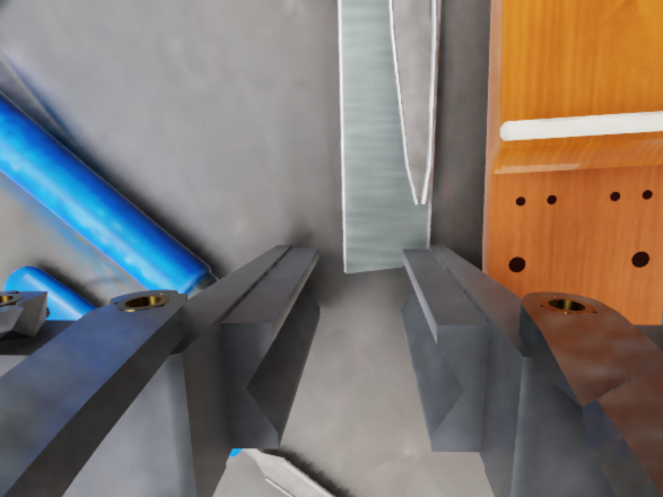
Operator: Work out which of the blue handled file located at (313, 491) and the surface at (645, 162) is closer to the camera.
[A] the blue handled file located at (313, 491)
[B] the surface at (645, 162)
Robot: [B]
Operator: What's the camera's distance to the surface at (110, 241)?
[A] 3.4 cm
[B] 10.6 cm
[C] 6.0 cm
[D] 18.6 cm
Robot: [B]
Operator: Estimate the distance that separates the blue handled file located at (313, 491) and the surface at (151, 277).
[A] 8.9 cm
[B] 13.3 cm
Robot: [A]
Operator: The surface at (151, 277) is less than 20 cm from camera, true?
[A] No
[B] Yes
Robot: [B]
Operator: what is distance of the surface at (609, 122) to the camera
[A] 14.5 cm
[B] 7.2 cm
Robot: [B]
